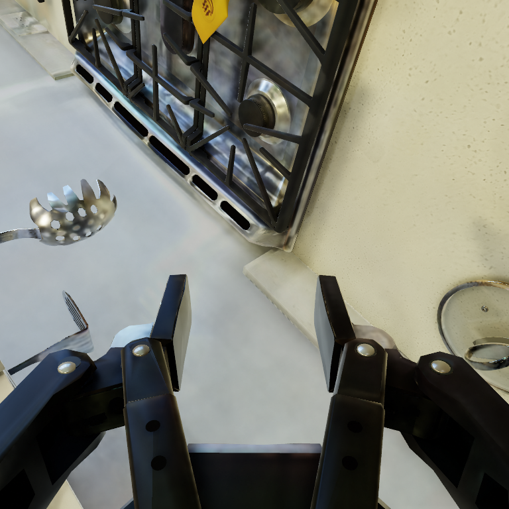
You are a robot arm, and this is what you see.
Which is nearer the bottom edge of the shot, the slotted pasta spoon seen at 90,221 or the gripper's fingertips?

The gripper's fingertips.

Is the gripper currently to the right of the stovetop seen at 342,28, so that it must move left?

No.

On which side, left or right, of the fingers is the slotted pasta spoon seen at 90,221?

Left.

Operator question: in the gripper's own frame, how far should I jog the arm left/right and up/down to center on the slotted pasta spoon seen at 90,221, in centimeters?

15.7 centimeters to the left and 8.5 centimeters down.

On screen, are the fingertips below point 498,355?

No.

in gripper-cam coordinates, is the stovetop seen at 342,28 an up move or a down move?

Up.

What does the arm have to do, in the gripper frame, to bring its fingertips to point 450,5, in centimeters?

20.4 centimeters to the right, 10.1 centimeters up and 37.2 centimeters forward.

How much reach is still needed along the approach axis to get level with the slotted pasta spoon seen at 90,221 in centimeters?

Roughly 25.2 centimeters.

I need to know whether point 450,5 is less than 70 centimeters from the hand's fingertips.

Yes.

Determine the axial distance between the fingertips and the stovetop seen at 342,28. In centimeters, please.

Roughly 42.8 centimeters.

